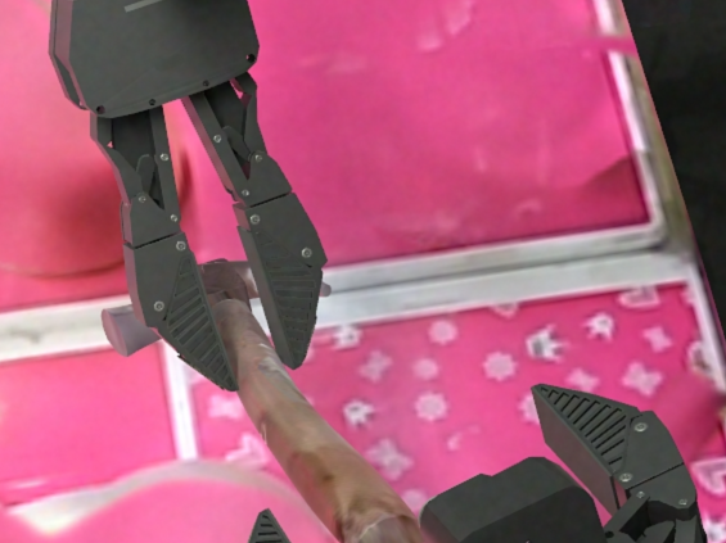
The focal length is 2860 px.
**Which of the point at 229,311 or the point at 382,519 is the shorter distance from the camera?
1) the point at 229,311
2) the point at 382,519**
2) the point at 382,519

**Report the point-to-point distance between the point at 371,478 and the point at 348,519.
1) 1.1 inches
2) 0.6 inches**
1) 1.1 inches

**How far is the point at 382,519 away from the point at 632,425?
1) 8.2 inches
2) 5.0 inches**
2) 5.0 inches

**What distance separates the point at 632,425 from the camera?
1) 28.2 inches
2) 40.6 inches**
2) 40.6 inches

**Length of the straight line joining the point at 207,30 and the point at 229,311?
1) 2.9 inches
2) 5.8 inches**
2) 5.8 inches

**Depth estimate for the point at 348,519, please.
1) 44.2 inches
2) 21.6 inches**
1) 44.2 inches

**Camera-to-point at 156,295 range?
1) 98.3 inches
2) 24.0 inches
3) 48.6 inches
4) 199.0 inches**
3) 48.6 inches

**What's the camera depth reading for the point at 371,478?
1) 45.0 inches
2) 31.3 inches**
1) 45.0 inches

